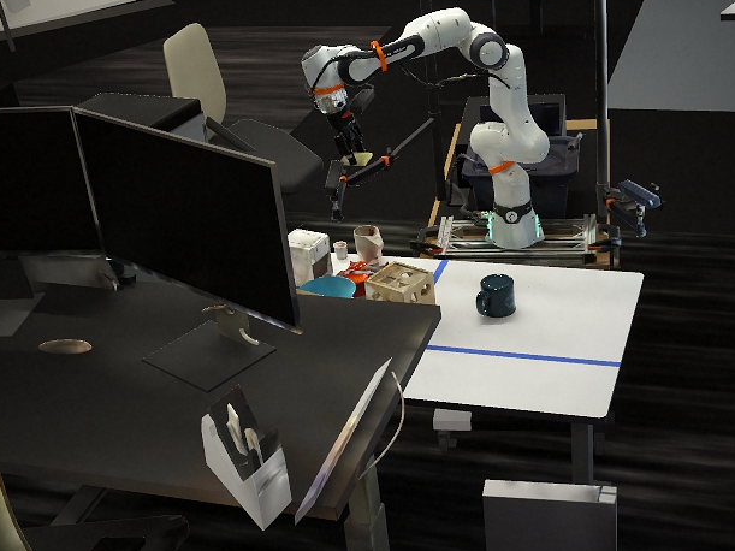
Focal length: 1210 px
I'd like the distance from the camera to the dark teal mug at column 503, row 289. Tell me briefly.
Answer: Estimated at 3.43m.
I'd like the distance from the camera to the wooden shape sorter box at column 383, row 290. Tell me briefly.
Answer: Estimated at 3.41m.
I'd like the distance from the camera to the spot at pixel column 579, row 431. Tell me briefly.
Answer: Estimated at 3.45m.
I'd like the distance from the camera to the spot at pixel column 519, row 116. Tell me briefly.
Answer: Estimated at 3.60m.
